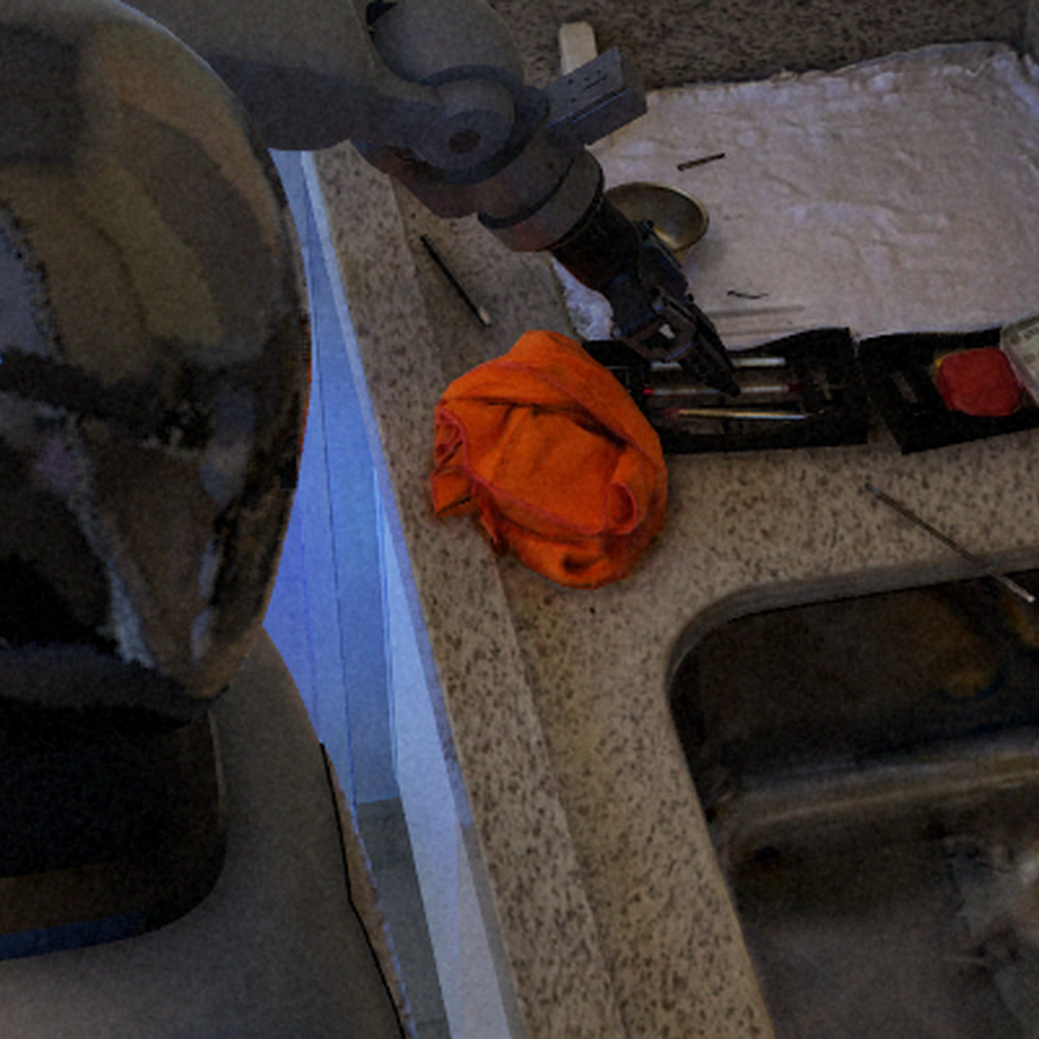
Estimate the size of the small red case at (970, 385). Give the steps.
True size ≈ 4.9 cm
Edges: (940, 392), (1015, 377)
Apparent size = √((1015 − 940)² + (392 − 377)²) = 76 px
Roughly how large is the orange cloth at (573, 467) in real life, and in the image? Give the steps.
True size ≈ 15.3 cm
Edges: (444, 393), (662, 519)
Apparent size = √((662 − 444)² + (519 − 393)²) = 252 px
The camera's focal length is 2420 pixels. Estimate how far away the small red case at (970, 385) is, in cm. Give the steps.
Depth = focal length × true size / apparent size = 2420 × 4.9 / 76 = 156.0 cm
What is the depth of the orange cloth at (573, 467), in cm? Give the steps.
Depth = focal length × true size / apparent size = 2420 × 15.3 / 252 = 146.9 cm
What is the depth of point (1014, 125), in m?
1.801
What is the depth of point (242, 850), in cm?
75.6
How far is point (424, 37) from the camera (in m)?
1.336
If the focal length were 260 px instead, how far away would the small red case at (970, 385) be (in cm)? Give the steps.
Depth = focal length × true size / apparent size = 260 × 4.9 / 76 = 16.8 cm
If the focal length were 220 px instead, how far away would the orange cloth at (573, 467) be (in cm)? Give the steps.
Depth = focal length × true size / apparent size = 220 × 15.3 / 252 = 13.4 cm
